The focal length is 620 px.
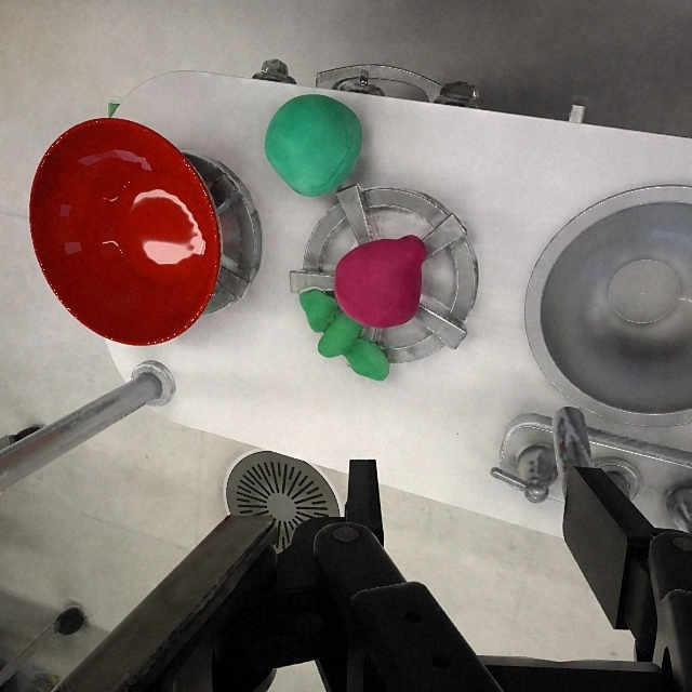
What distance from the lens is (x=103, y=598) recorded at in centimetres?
135.6

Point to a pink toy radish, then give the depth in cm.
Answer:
[383, 283], 39.9 cm

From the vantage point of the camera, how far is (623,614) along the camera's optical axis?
12.6cm

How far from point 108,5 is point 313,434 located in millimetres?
788

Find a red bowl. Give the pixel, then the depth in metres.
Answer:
(128, 225), 0.492 metres

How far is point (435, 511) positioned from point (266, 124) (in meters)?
0.735

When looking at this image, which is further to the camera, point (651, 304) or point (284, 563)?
point (651, 304)

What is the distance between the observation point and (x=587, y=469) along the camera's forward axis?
154 mm

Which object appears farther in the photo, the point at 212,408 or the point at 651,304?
the point at 212,408

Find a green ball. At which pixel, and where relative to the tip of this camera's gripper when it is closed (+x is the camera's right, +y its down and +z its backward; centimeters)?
[304,133], offset (-5.9, -17.3, -22.9)

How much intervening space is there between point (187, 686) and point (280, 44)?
3.005ft

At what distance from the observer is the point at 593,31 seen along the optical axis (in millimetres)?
743

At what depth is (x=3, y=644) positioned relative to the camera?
1.533 m

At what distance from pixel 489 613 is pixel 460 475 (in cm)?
66.1

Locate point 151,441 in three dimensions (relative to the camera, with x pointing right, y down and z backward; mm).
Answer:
(-367, 181, -1172)

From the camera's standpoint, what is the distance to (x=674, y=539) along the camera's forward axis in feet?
0.383

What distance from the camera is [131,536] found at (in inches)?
49.92

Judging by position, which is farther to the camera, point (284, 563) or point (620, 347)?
point (620, 347)

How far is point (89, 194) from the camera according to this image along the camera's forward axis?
47.7cm

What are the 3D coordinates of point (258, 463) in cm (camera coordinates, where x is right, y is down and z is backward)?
(-15.5, 20.9, -110.3)
